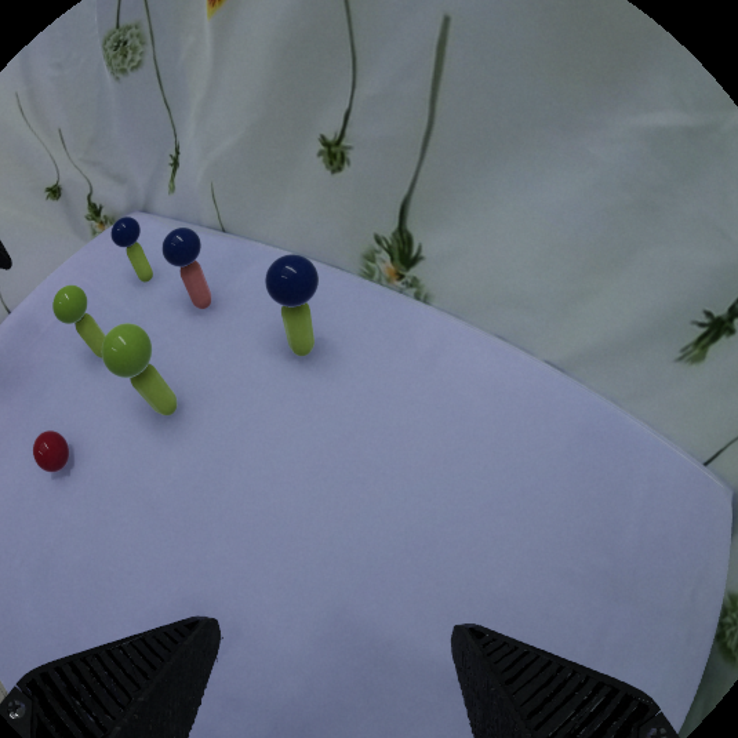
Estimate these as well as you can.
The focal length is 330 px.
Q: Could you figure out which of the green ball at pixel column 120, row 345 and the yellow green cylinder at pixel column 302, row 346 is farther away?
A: The yellow green cylinder
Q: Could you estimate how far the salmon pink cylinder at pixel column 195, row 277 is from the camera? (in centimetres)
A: 25.8 centimetres
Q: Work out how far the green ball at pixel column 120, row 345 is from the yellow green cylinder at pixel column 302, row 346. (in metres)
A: 0.130 metres
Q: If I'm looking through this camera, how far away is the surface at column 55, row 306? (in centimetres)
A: 18.4 centimetres
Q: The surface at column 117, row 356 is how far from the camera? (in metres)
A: 0.153 metres
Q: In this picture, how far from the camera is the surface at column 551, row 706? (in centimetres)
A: 2.9 centimetres
